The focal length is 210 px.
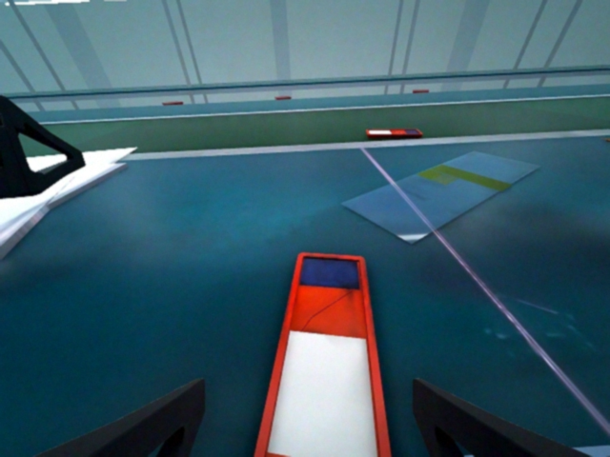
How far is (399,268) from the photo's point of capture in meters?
0.171

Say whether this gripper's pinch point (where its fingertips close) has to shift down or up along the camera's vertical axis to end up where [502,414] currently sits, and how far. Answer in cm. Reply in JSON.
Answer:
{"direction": "down", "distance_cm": 1.9}

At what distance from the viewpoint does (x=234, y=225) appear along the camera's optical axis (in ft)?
0.749

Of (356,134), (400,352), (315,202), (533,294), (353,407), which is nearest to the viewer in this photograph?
(353,407)

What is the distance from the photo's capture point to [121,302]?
155 mm

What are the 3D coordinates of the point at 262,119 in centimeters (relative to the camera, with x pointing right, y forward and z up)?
(-15.1, 75.8, 38.8)

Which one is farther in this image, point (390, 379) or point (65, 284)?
point (65, 284)

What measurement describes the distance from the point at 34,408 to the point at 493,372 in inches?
9.17

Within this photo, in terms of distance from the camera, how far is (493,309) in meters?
0.139

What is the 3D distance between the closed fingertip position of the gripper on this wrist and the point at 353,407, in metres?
0.027

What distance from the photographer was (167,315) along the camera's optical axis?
0.145 m

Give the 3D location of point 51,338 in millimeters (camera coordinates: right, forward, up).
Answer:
(-160, 135, -70)

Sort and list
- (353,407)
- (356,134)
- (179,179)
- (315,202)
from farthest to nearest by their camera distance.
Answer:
1. (356,134)
2. (179,179)
3. (315,202)
4. (353,407)

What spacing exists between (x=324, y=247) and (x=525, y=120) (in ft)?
2.566

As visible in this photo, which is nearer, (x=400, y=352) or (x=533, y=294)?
(x=400, y=352)

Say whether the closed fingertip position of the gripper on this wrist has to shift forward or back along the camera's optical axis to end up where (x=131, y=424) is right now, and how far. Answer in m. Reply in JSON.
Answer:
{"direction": "back", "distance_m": 0.033}

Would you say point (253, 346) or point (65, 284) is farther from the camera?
point (65, 284)

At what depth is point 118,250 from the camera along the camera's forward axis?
0.661 feet

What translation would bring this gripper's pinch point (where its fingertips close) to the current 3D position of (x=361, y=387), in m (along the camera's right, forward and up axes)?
(0.026, 0.017, -0.010)

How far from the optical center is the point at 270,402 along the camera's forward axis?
0.097 m

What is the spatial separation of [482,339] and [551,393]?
3.0 centimetres

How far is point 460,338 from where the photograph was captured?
4.95 inches

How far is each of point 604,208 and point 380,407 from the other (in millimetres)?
332

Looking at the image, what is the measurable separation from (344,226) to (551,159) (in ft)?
1.285

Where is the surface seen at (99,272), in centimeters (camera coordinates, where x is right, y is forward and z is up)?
(-17.3, 17.9, -3.7)

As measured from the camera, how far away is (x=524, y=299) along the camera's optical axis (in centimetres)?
14.5

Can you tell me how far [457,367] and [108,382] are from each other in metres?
0.186
